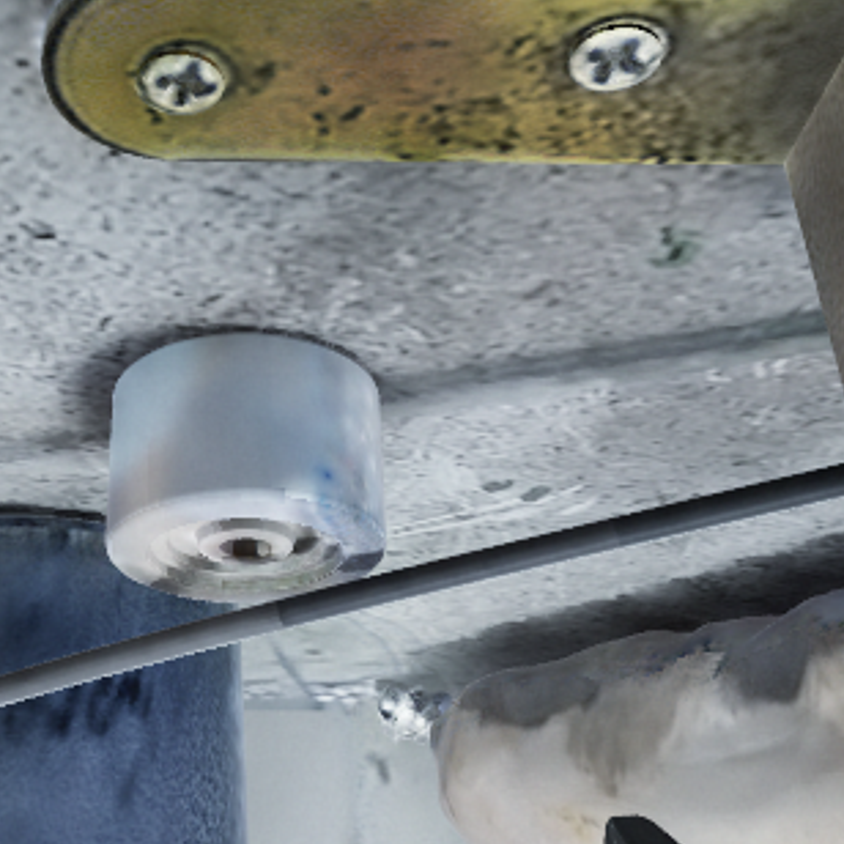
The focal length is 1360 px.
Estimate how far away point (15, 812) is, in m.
0.164
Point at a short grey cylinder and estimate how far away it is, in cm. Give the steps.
Position in the image: (247, 439)
Edge pixels: (110, 467), (383, 467)
Apparent size = 383 − 110 = 273 px
True size ≈ 2.9 cm
Distance = focal length × true size ÷ apparent size = 1360 × 2.9 ÷ 273 = 14.4 cm
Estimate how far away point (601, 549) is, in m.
0.139
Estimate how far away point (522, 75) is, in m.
0.107
